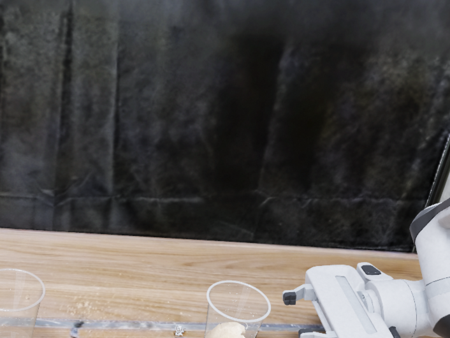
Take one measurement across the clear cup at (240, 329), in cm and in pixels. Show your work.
Physical size: about 8.2 cm
Edges: (204, 326), (260, 331)
Size in the image = sqrt((260 - 204)^2 + (331 - 326)^2) = 56 px
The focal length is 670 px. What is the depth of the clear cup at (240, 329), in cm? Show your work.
Distance from the camera = focal length * physical size / size in the image = 670 * 8.2 / 56 = 98.1 cm
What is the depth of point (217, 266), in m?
1.262
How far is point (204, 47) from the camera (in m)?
1.159
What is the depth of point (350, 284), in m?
1.019
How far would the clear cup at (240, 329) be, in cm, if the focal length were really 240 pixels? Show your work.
Distance from the camera = focal length * physical size / size in the image = 240 * 8.2 / 56 = 35.1 cm
